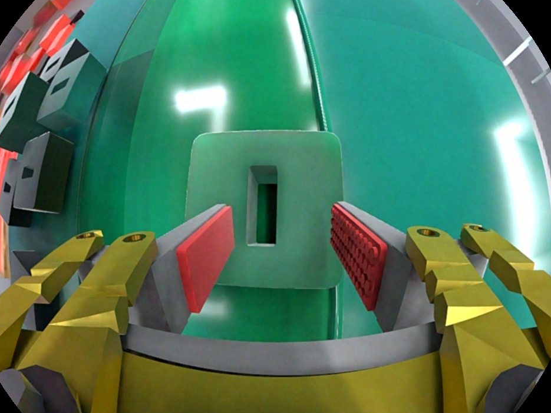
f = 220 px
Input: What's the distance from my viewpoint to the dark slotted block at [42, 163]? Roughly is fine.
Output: 6 in
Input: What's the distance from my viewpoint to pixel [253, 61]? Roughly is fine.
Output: 8 in
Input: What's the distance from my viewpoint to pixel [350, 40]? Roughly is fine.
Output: 8 in
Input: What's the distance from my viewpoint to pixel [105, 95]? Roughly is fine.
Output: 9 in
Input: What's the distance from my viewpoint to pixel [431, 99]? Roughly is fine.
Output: 7 in
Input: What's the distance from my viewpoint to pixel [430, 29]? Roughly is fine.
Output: 8 in
